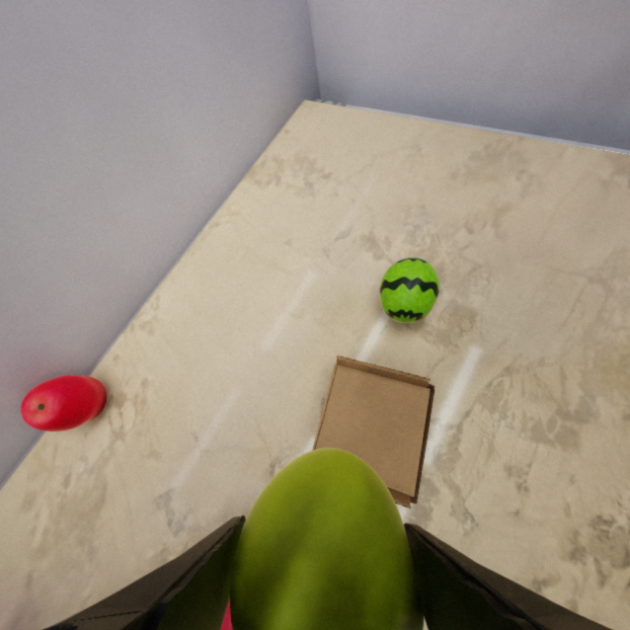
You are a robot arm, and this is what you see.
1. Does the point at (450, 337) appear closer to the camera than the green fruit at pixel (326, 548) in this picture?
no
2. Estimate the camera's range to the point at (542, 432). Reply in plain English.
23.7 cm or so.
3. What's the camera depth reading for the green striped watermelon at pixel (404, 291)? Reply in plain English.
Estimated at 26.0 cm.
4. depth from camera for the point at (419, 255)
Reply in plain English.
About 34.5 cm from the camera.
5. Can you tell if the point at (493, 538) is closer to the camera than the point at (22, 610)?
yes
6. camera to the point at (568, 70) distance pls
Reply in plain English.
I'd say 35.1 cm.
7. Is the point at (187, 463) in excess of 20 cm from the lens?
yes
